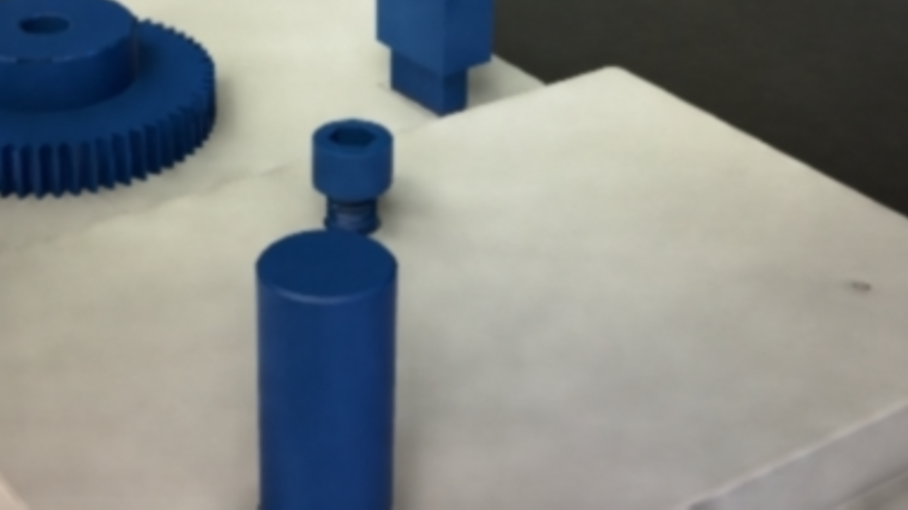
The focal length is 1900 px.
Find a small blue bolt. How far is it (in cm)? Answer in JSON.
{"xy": [356, 168], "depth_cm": 28.9}
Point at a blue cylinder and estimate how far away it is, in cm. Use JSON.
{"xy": [346, 463], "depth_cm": 22.2}
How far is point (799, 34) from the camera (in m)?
0.419
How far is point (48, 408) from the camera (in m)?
0.254
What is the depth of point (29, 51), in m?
0.342
